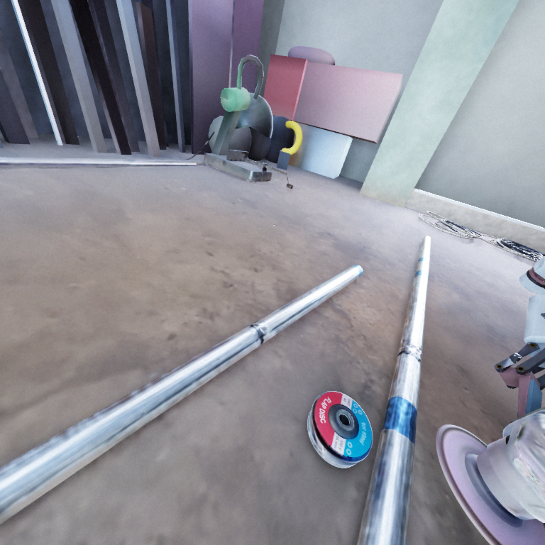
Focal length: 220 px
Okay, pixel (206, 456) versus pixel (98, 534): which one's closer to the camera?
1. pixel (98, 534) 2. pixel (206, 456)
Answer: 1.
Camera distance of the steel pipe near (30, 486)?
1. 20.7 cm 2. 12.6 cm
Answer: 1.
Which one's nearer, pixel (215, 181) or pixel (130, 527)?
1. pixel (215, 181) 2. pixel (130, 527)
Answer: 2.
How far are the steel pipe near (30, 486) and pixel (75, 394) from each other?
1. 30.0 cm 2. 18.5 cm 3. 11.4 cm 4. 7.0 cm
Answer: 3.
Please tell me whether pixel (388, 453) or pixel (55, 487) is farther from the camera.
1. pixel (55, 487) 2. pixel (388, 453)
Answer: 2.
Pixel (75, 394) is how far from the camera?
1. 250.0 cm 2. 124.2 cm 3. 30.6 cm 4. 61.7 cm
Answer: 3.
